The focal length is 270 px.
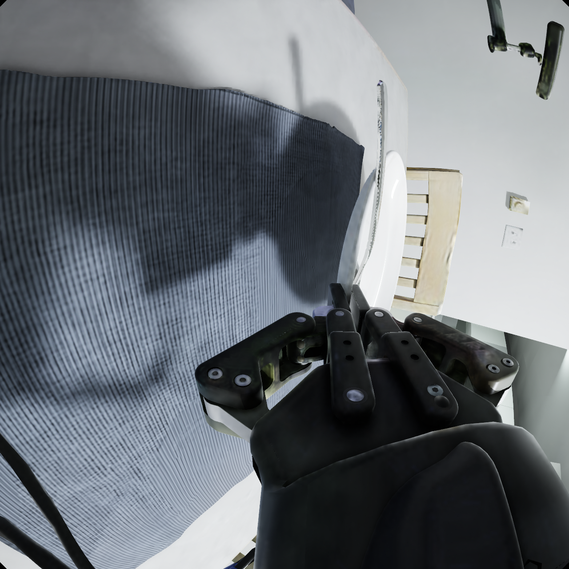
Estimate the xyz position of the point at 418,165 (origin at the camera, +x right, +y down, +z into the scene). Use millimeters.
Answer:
(683, -608, 1198)

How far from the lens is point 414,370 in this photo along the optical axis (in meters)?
0.079

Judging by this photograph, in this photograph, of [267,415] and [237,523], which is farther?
[237,523]

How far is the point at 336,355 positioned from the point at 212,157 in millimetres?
113

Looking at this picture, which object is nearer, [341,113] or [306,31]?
[306,31]

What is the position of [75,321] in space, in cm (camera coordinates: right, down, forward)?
(-8.6, 1.5, 8.9)

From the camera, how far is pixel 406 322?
0.387ft

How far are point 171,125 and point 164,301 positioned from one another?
0.278ft

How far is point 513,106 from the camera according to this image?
0.780 metres

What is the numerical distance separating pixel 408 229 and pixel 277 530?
1513 mm

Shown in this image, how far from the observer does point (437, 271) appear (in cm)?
69.9

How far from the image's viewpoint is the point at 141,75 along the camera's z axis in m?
0.084

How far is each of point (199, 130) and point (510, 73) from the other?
5.195 feet

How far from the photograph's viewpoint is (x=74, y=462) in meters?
0.089

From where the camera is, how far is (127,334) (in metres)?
0.112

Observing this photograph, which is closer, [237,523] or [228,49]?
[228,49]

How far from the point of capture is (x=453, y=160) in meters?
1.081
